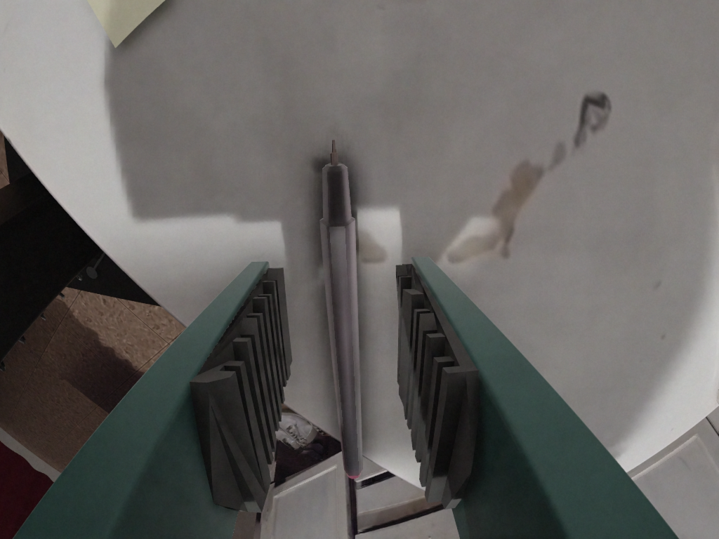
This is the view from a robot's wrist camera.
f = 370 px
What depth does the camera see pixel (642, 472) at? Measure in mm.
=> 498mm
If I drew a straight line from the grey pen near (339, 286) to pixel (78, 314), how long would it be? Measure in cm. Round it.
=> 148cm
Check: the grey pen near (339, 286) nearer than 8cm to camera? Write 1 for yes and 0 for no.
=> 0
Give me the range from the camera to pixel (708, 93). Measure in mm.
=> 74mm
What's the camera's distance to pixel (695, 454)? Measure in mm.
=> 438mm
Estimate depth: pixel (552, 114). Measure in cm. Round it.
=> 8cm
